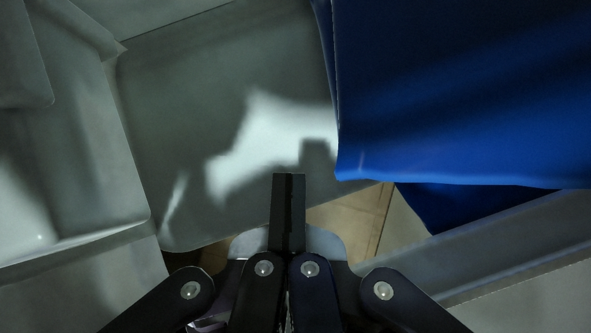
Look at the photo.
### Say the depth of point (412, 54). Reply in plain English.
It's 11.1 centimeters away.

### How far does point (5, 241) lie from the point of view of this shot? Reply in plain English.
Around 6.3 centimeters.

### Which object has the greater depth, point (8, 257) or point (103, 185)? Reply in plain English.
Point (103, 185) is more distant.

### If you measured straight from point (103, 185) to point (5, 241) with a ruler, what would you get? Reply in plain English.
About 2.5 centimeters apart.

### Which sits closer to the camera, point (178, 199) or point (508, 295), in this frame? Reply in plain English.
Point (178, 199), I think.

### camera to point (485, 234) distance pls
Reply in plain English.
13.2 centimeters from the camera.

